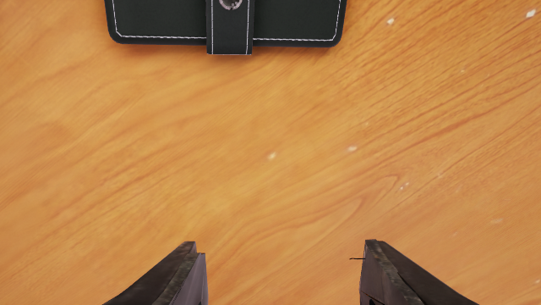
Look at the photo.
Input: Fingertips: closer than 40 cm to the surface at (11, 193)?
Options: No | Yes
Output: Yes
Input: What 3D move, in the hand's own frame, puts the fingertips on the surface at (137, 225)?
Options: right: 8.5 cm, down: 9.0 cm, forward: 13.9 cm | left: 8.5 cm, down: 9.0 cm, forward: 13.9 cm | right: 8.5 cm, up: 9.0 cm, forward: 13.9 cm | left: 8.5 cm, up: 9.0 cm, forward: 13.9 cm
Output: left: 8.5 cm, down: 9.0 cm, forward: 13.9 cm
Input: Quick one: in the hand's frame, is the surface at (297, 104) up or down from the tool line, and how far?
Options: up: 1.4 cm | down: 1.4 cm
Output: down: 1.4 cm
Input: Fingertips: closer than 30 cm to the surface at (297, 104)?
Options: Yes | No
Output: Yes
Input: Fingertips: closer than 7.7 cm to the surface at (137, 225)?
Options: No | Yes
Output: No
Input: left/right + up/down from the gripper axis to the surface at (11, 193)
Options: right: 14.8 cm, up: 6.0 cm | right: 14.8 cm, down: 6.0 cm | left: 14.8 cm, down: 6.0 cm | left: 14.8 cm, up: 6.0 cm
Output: left: 14.8 cm, down: 6.0 cm
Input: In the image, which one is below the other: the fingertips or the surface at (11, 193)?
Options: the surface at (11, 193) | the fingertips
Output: the fingertips
